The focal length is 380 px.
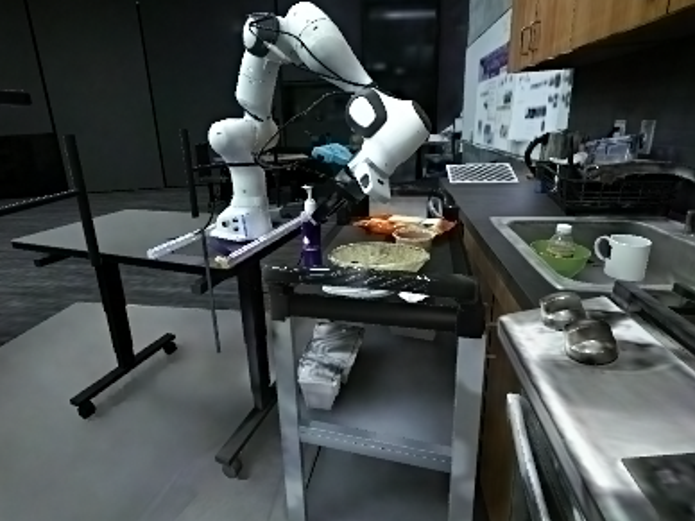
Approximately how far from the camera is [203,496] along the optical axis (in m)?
1.289

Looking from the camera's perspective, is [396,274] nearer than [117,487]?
Yes

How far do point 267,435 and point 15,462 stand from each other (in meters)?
0.960

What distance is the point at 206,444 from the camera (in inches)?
58.33

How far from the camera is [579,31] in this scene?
1.178 m

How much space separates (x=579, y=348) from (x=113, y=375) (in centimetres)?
189.8

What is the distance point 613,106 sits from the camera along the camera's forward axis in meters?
1.567

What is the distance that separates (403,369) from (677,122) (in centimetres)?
112.9

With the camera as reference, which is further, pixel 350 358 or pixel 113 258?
pixel 113 258

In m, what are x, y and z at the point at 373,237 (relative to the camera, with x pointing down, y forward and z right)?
(-0.088, 1.228, 0.065)

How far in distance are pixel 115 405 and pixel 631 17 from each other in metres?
2.254

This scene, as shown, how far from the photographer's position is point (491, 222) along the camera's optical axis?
121.6cm

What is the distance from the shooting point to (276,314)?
807 mm

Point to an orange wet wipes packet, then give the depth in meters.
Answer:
(432, 224), 1.186 meters

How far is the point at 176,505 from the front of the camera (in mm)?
1256

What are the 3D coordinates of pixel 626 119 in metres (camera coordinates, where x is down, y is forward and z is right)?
(-0.547, 1.494, 1.015)

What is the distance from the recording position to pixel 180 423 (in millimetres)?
1575

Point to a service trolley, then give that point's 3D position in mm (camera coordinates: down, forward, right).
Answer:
(400, 475), at (627, 1221, 135)

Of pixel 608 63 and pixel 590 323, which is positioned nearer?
pixel 590 323
